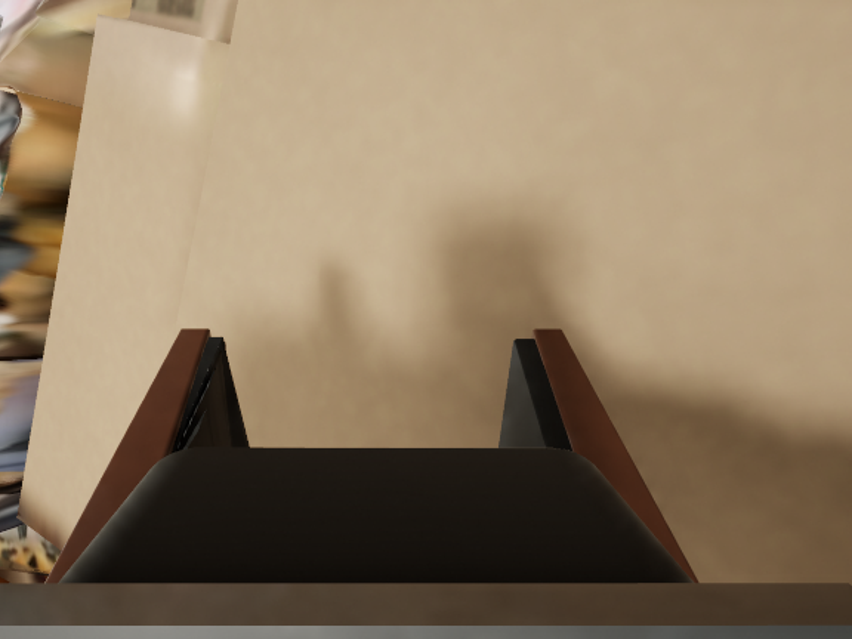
1. Does the ray from the fingers go within 1.5 cm of pixel [420, 111]?
A) Yes B) No
B) No
2. What forward distance along the tool axis separates the fingertips from pixel [420, 111]?
A) 1.3 cm B) 2.4 cm C) 4.3 cm D) 7.6 cm
D) 7.6 cm
3. Should the TCP slide left or right to align with pixel [812, 101]?
A) left B) right
B) right
4. Quick check: fingertips to pixel [812, 101], along the approach axis, how far?
A) 5.5 cm B) 3.4 cm
B) 3.4 cm
